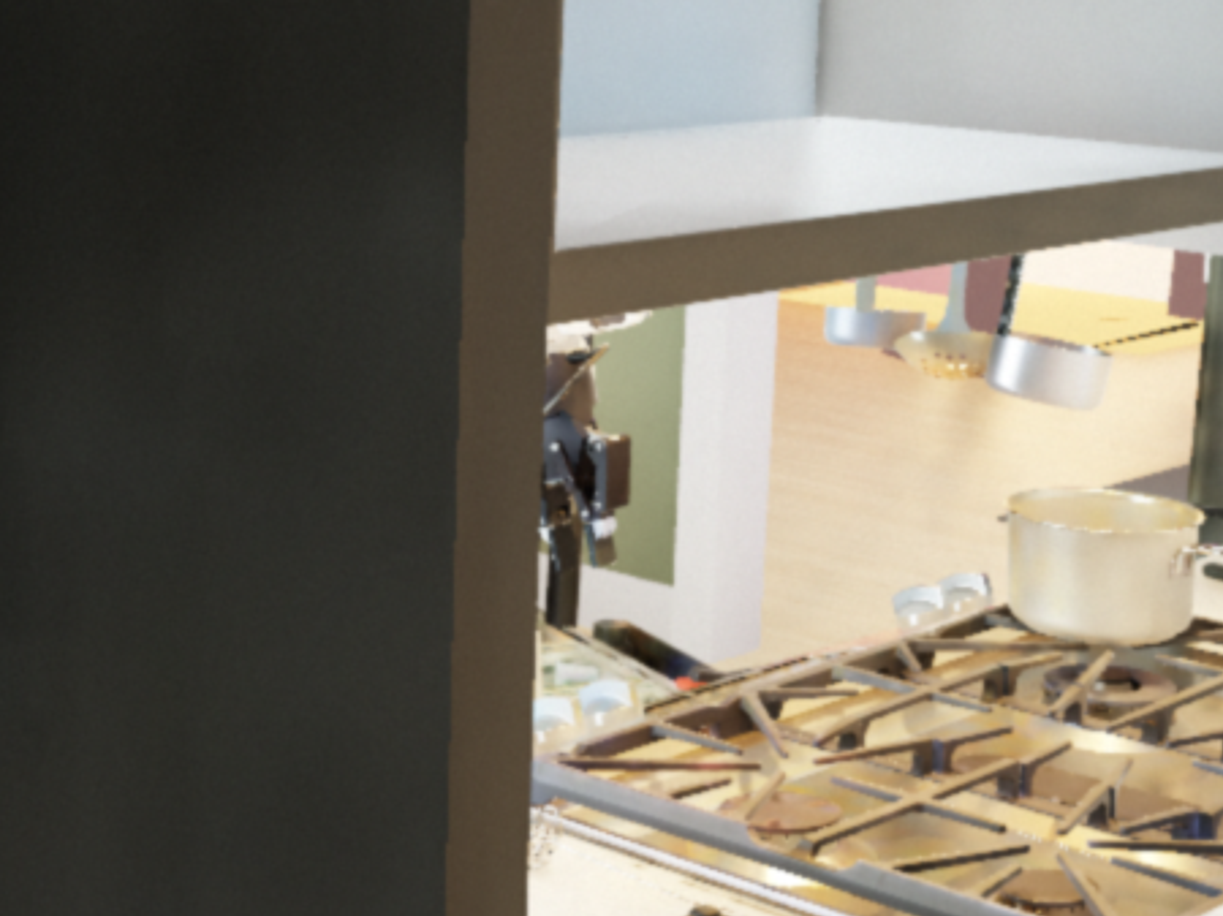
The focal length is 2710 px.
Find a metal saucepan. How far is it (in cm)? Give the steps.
Pixel: (1080, 536)
Opposite edges: (1008, 565), (1195, 565)
Size in the image = 1195 - 1008 = 187 px
True size ≈ 15.8 cm
Distance = focal length × true size / size in the image = 2710 × 15.8 / 187 = 229.0 cm
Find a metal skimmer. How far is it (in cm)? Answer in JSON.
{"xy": [958, 368], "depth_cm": 174.0}
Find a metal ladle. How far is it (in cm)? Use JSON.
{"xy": [1077, 365], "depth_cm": 166.7}
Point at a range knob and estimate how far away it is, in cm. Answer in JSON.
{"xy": [604, 694], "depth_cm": 222.6}
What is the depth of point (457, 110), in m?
0.98
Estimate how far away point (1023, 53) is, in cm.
157.3
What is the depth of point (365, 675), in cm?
106.2
